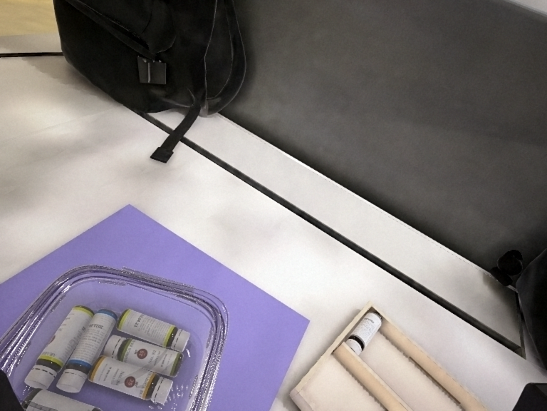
**Question:** From where the camera stands, is the bottle near column 369, row 324 or the spot at pixel column 195, row 106 closer? Reply in plain English.
**Answer:** I'd say the bottle near column 369, row 324.

**Question:** Camera-to-black bag near column 144, row 69 range? Reply in plain English.
**Answer:** Approximately 62.9 centimeters.

**Question:** At what distance from the camera does the spot at pixel column 241, row 168 appear? Reply in plain English.
**Answer:** It's 65.3 centimeters away.

**Question:** Which is at a greater distance from the camera, the spot at pixel column 406, row 112 or the spot at pixel column 67, row 215? Reply in plain English.
**Answer:** The spot at pixel column 406, row 112, I'd say.

**Question:** closest to cam between the spot at pixel column 439, row 250 and the spot at pixel column 382, row 346? Reply in plain English.
**Answer:** That's the spot at pixel column 382, row 346.

**Question:** So how far away from us is the spot at pixel column 540, row 257 in this picture? Reply in plain English.
**Answer:** I'd estimate 54.6 centimeters.

**Question:** How far apart are the spot at pixel column 67, row 215 and the bottle near column 369, row 324 in real space, point to point? Reply in plain English.
**Answer:** About 44.9 centimeters, straight-line.

**Question:** The black bag near column 144, row 69 from the spot at pixel column 382, row 346, distance? Reply in plain English.
**Answer:** Around 64.5 centimeters, point to point.

